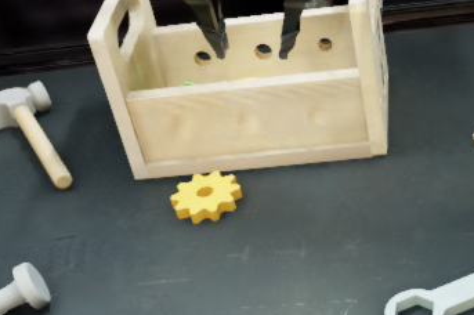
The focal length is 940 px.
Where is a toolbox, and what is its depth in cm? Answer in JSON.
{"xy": [353, 108], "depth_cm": 71.7}
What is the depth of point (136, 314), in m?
0.64
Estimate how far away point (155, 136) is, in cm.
74.2
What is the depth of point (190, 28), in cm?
79.6
